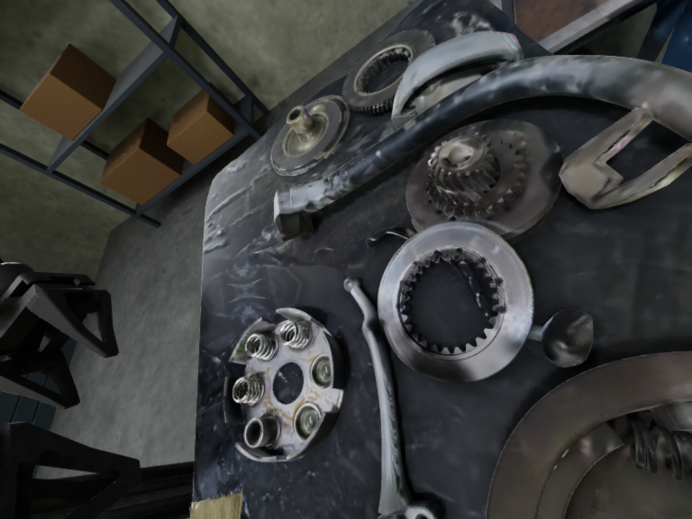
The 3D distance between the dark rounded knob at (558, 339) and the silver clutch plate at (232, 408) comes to 23.5 cm.
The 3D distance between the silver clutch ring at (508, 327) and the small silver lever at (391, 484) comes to 10.7 cm.
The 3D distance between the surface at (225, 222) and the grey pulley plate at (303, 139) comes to 14.3 cm.
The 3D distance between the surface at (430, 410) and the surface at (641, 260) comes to 14.1 cm.
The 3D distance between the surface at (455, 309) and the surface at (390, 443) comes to 9.0 cm.
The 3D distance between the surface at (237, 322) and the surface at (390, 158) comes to 21.2 cm.
